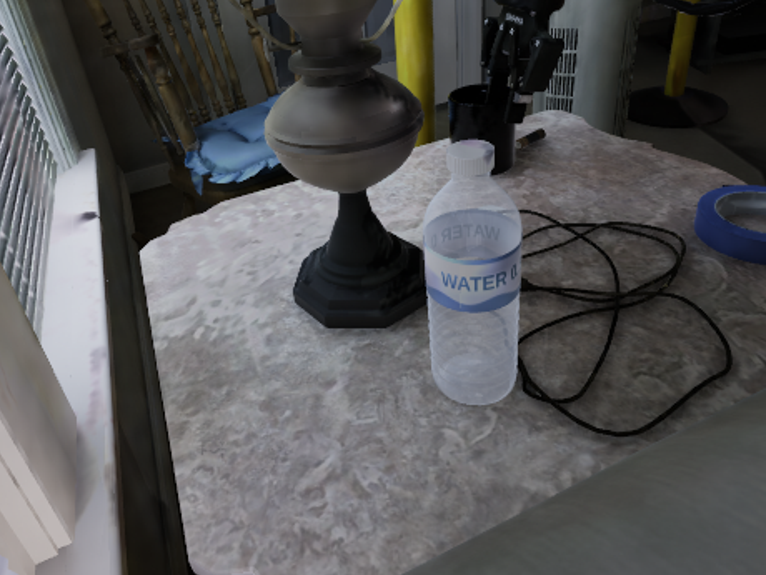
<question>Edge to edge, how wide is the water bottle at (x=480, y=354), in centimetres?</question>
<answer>6.2</answer>
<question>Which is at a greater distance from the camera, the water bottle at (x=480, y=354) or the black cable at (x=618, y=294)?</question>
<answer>black cable</answer>
